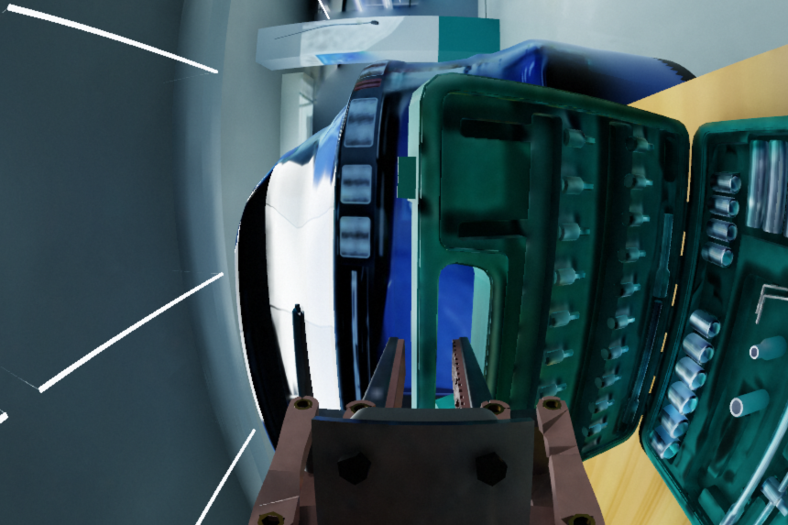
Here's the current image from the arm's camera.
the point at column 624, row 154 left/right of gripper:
Right.
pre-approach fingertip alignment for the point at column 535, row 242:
0.06 m right; 0.05 m up.
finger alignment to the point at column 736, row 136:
0.18 m right; 0.12 m up.
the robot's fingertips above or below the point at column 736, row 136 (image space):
Below.
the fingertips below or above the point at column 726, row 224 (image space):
Below.
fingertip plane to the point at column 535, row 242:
0.03 m.
